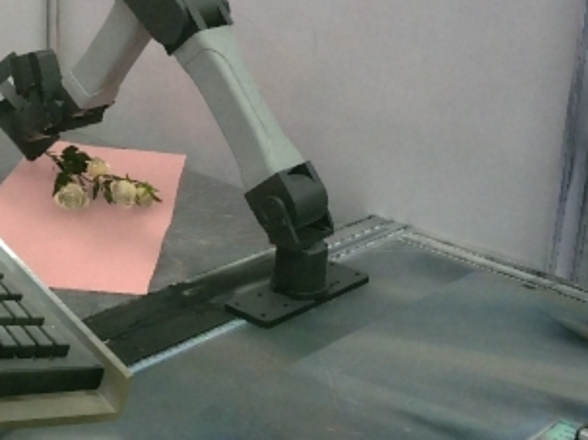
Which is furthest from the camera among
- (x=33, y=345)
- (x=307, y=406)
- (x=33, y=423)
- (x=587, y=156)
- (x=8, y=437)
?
(x=587, y=156)

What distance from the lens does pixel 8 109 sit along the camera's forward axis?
5.085ft

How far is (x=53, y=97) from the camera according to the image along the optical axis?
142.8 centimetres

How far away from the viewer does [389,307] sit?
129.4cm

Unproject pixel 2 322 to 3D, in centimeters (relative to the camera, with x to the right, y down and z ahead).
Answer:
(-10.2, 3.6, 36.7)

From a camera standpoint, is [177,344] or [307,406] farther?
[177,344]

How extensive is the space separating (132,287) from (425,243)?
0.436 meters

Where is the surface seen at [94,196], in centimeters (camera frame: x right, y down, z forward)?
(-29.6, -3.4, 156.0)

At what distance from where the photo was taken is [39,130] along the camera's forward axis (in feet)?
4.821

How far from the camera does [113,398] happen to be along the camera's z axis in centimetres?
35.5

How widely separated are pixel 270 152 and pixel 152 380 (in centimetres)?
31.4

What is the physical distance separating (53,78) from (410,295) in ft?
1.883

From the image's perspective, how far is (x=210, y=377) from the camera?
1100 millimetres

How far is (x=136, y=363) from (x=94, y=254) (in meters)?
0.290

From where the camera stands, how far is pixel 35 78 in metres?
1.458

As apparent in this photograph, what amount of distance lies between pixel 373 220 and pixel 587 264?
12.01 inches

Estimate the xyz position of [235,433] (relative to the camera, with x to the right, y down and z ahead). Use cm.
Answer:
(-5.5, 19.8, 100.5)

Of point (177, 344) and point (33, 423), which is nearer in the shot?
point (33, 423)

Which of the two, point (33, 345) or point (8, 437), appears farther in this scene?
point (8, 437)

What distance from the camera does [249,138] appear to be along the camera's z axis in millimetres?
1255

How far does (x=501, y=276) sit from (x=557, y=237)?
10.2 centimetres

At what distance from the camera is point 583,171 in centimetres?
140.2

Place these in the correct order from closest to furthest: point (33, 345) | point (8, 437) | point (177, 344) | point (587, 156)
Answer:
point (33, 345), point (8, 437), point (177, 344), point (587, 156)
